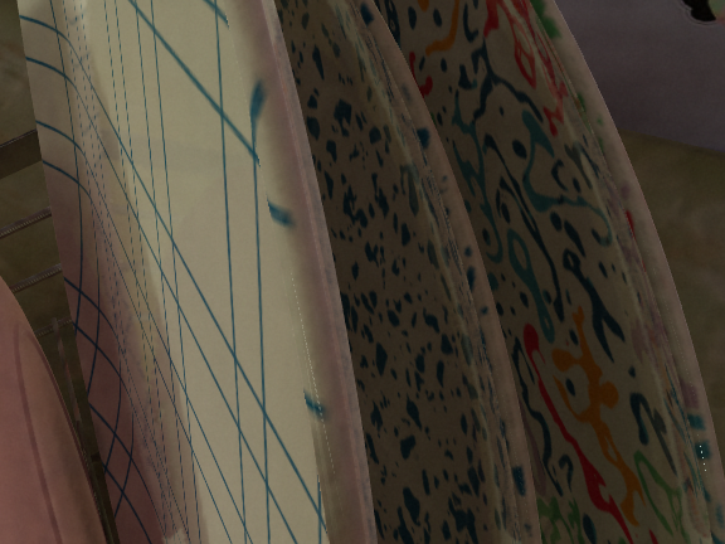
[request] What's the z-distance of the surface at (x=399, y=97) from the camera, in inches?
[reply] roughly 6.0 in
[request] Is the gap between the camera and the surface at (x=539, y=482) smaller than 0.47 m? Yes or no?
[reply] yes
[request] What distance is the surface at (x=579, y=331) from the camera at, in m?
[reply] roughly 0.169 m
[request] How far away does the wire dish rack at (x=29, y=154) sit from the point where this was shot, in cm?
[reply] roughly 33.5 cm
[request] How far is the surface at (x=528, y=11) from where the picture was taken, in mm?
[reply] roughly 142 mm
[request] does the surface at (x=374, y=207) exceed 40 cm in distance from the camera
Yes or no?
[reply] no
